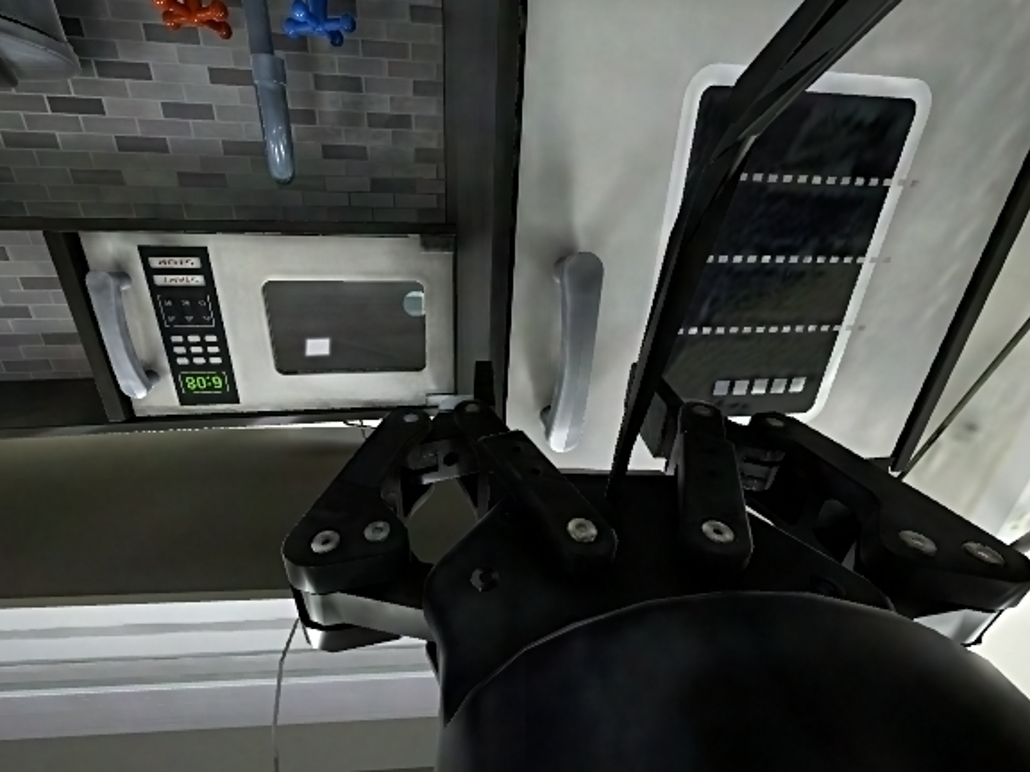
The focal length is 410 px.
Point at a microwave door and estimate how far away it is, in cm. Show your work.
Position in the image: (147, 299)
Opposite edges: (266, 234), (266, 410)
Size in pixels = 410 - 234 = 176 px
Real size ~ 15.0 cm
Distance = focal length * real size / size in pixels = 410 * 15.0 / 176 = 34.9 cm
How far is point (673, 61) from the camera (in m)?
0.17
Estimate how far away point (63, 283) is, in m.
0.30
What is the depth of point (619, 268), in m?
0.20
